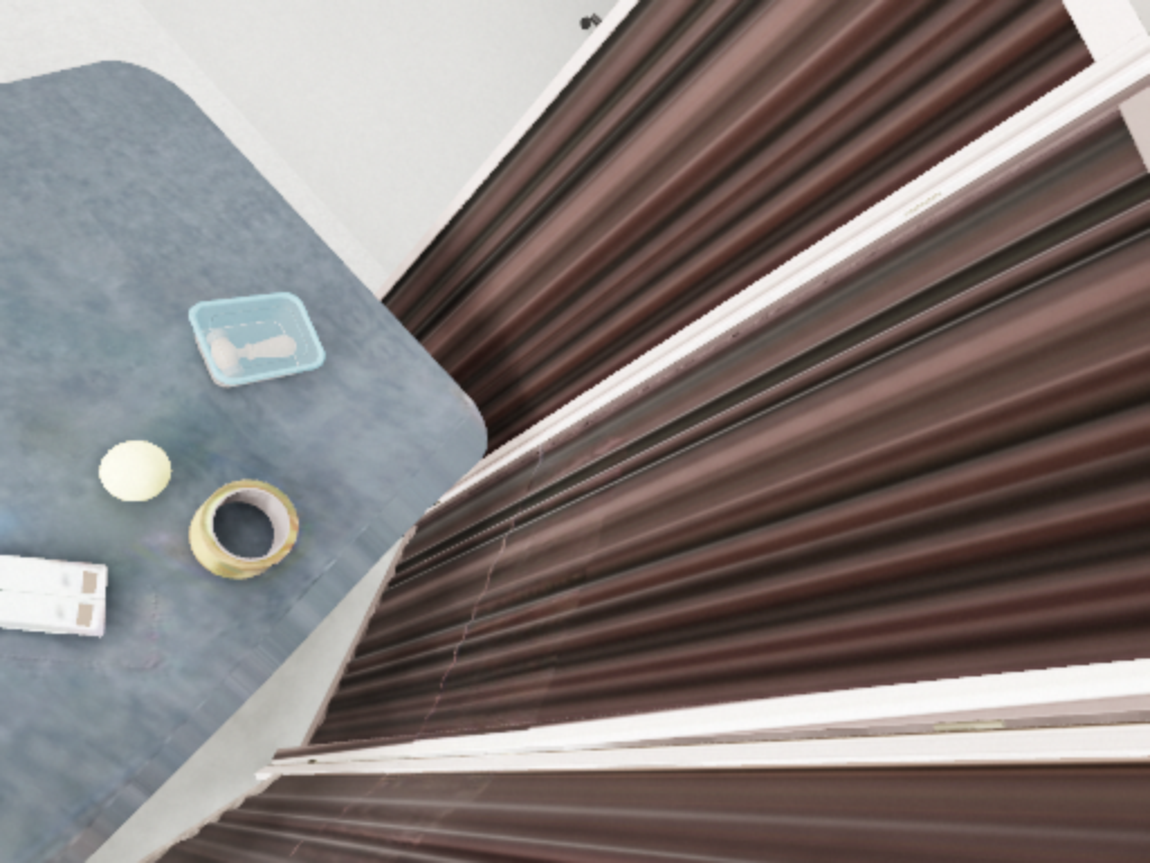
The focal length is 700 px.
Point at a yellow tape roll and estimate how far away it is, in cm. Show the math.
Location: (227, 493)
Endpoints: (244, 480), (244, 577)
Size in pixels = 577 - 480 = 97 px
Actual size ≈ 12.3 cm
Depth = focal length × actual size / size in pixels = 700 × 12.3 / 97 = 88.8 cm
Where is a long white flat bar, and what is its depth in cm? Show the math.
Location: (79, 587)
Endpoints: (48, 630), (55, 559)
Size in pixels = √((55 - 48)² + (630 - 559)²) = 71 px
Actual size ≈ 7.7 cm
Depth = focal length × actual size / size in pixels = 700 × 7.7 / 71 = 75.9 cm
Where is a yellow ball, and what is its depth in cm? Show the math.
Location: (133, 464)
Endpoints: (134, 440), (134, 501)
Size in pixels = 501 - 440 = 61 px
Actual size ≈ 7.2 cm
Depth = focal length × actual size / size in pixels = 700 × 7.2 / 61 = 82.6 cm
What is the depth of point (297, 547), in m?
0.976
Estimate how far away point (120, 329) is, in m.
0.930
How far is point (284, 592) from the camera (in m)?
0.944
